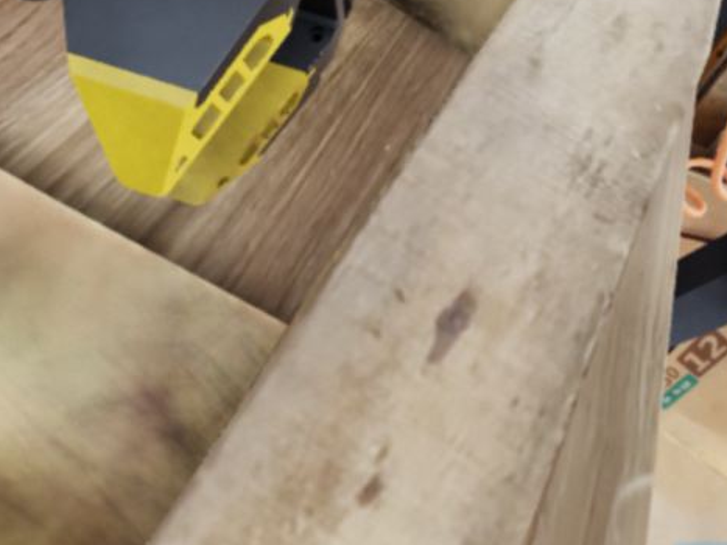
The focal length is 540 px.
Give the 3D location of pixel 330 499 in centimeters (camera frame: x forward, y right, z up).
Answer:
(12.7, -0.8, -5.4)

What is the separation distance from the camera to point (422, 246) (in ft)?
0.53

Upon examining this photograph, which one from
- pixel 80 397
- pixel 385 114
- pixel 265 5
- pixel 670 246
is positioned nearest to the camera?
pixel 265 5

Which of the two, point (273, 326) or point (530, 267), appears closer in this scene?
point (530, 267)

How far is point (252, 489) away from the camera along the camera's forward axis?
0.12 m

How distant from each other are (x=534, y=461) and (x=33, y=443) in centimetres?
14.0

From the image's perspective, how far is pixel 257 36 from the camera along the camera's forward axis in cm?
13.4

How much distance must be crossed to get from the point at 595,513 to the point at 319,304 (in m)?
0.17

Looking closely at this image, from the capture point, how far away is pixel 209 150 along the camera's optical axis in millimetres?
188

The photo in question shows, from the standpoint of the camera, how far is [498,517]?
0.14 m

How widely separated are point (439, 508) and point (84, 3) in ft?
0.50

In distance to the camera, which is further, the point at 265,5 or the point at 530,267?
the point at 530,267

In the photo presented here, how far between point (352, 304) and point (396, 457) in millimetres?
41

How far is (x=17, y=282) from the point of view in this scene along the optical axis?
162mm

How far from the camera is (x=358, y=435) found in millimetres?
135

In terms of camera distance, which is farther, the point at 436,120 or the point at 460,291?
the point at 436,120

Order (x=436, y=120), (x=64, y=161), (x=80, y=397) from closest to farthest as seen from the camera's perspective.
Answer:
(x=80, y=397)
(x=436, y=120)
(x=64, y=161)

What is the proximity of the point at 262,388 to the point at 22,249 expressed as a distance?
10.2cm

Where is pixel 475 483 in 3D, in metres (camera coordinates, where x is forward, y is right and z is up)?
(0.139, 0.027, -0.053)

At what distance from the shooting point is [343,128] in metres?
0.28

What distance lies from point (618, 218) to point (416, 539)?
122 millimetres

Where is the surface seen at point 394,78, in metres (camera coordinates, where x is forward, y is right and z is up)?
(0.321, 0.016, 0.114)

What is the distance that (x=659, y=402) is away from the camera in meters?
0.28
